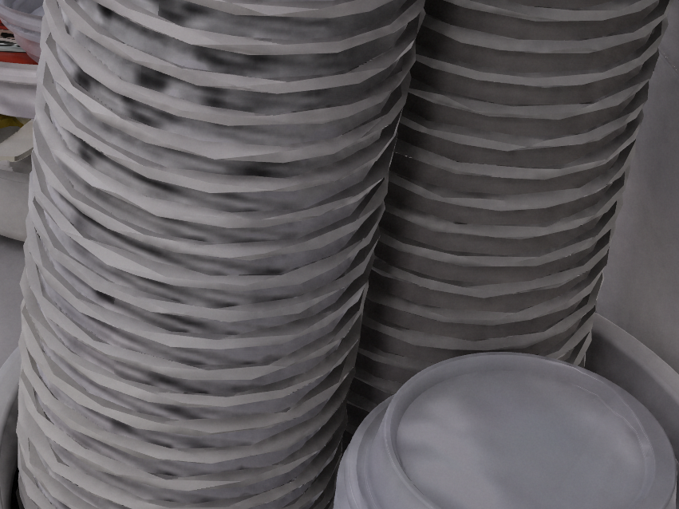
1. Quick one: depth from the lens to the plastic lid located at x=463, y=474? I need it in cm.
53.0 cm
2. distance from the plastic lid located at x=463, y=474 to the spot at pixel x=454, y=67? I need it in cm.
10.0 cm
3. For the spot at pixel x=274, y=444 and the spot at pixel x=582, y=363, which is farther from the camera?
The spot at pixel x=582, y=363
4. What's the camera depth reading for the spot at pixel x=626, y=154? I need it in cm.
58.2 cm
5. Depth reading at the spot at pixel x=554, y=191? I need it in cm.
56.3 cm
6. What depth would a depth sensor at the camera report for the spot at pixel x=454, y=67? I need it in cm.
53.5 cm
